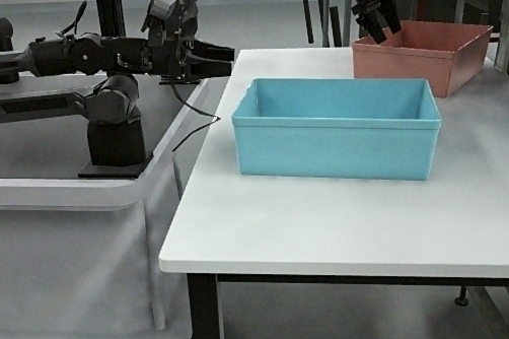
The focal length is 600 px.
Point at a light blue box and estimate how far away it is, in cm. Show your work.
Location: (351, 138)
Edges: (233, 128), (438, 130)
Apparent span = sqrt((438 - 233)**2 + (130 - 128)**2) = 205 px
Real span ~ 31.1 cm
Distance = focal length * real span / apparent span = 600 * 31.1 / 205 = 91.0 cm
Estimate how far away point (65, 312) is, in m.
1.34
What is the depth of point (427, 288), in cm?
193.3
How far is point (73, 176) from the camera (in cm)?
103.0
